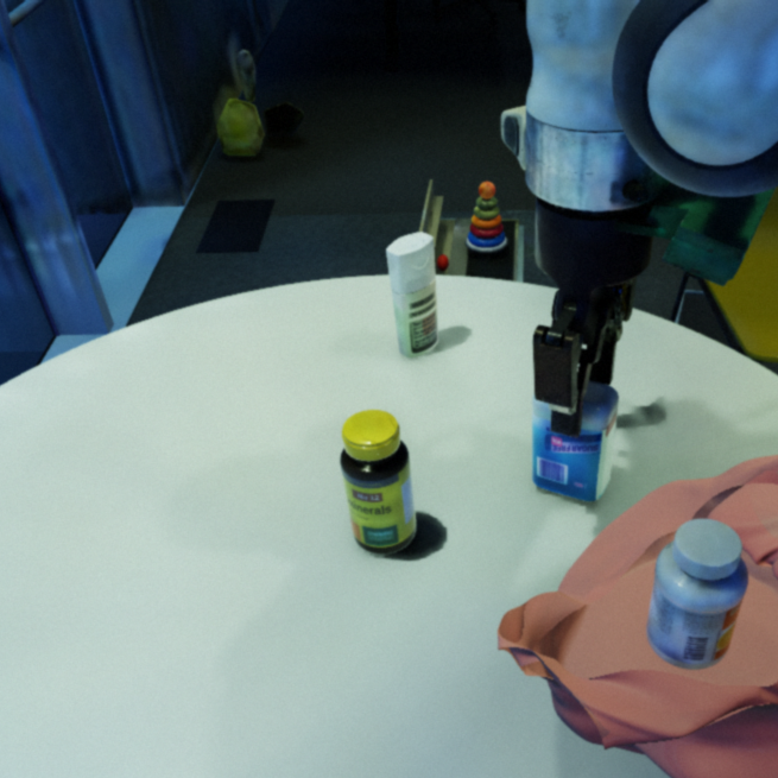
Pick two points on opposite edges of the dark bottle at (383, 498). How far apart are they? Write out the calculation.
Physical size ≈ 4.9 cm
Edges: (347, 503), (413, 494)
Size in pixels = sqrt((413 - 347)^2 + (503 - 494)^2) = 67 px
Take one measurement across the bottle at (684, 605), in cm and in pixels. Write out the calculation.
Physical size ≈ 5.3 cm
Edges: (651, 598), (737, 618)
Size in pixels = sqrt((737 - 651)^2 + (618 - 598)^2) = 88 px
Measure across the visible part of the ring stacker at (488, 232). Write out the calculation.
Physical size ≈ 15.6 cm
Edges: (482, 256), (497, 199)
Size in pixels = sqrt((497 - 482)^2 + (256 - 199)^2) = 59 px
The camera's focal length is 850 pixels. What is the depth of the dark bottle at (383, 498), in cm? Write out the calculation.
Distance from the camera = focal length * physical size / size in pixels = 850 * 4.9 / 67 = 62.2 cm
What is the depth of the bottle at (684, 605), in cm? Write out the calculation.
Distance from the camera = focal length * physical size / size in pixels = 850 * 5.3 / 88 = 51.2 cm
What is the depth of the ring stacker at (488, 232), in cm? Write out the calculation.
Distance from the camera = focal length * physical size / size in pixels = 850 * 15.6 / 59 = 224.7 cm
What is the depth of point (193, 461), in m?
0.741
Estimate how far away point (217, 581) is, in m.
0.636
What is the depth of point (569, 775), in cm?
50.8
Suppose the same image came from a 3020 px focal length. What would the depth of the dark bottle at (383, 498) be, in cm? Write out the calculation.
Distance from the camera = focal length * physical size / size in pixels = 3020 * 4.9 / 67 = 220.9 cm
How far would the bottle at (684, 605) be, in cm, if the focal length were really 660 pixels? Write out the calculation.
Distance from the camera = focal length * physical size / size in pixels = 660 * 5.3 / 88 = 39.8 cm
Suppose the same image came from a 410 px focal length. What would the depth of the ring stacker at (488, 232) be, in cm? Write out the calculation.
Distance from the camera = focal length * physical size / size in pixels = 410 * 15.6 / 59 = 108.4 cm
